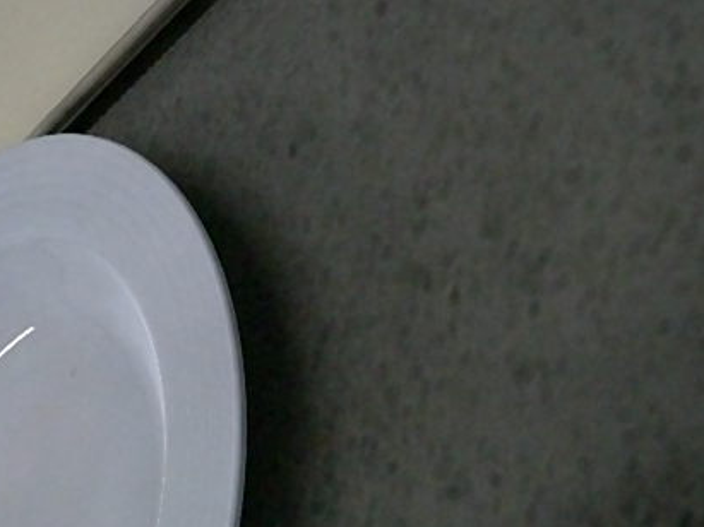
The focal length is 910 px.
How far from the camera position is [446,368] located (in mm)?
212

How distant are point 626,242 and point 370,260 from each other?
2.52 inches

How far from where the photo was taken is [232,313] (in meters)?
0.21

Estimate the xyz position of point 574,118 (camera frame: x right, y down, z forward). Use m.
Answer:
(0.050, -0.032, 0.216)

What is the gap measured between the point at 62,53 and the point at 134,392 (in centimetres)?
15.6

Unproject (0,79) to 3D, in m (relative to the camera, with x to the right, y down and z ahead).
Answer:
(-0.147, -0.077, 0.375)

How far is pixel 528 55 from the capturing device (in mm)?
229

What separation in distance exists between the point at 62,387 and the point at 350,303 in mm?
109

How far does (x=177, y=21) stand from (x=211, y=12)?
0.055 feet

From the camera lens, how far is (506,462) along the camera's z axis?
0.20 meters

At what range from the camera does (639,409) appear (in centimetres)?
18.4

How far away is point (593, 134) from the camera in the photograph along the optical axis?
21.2cm

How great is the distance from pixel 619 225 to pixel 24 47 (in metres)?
0.27

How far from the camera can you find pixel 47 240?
27.5 centimetres

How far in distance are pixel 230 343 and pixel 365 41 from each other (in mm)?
105

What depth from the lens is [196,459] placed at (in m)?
0.20

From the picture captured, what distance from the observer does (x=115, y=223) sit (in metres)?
0.25

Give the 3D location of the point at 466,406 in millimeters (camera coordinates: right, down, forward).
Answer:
(26, 32, 205)
